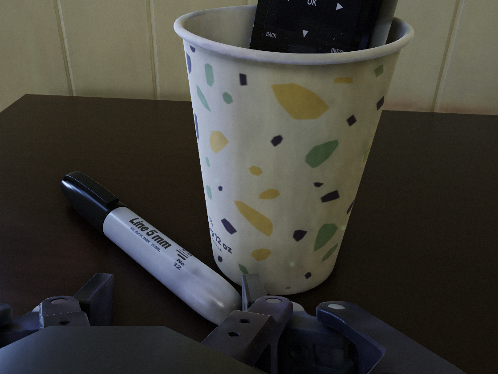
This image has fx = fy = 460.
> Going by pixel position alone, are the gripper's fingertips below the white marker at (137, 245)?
Yes.
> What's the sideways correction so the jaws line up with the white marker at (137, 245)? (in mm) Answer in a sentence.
The lateral offset of the white marker at (137, 245) from the gripper fingertips is 20 millimeters left.
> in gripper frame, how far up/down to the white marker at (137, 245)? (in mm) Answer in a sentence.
For the arm to point straight at the white marker at (137, 245), its up/down shift in the end effector's frame is 17 millimeters up.
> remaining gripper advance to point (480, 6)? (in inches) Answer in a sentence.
Ignoring sideways offset, point (480, 6) is ahead of the fingertips along the tool axis by 6.8 inches.
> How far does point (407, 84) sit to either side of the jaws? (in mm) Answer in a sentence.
The left/right gap between the gripper fingers and point (407, 84) measures 183 millimeters right.
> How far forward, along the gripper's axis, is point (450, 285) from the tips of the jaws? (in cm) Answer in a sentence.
Along the tool axis, point (450, 285) sits beyond the tool tip by 1.7 centimeters.
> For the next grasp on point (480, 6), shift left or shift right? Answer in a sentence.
The side of the gripper that point (480, 6) is on is the right.
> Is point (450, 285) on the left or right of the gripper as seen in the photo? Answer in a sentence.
In the photo, point (450, 285) is found to the right of the gripper.
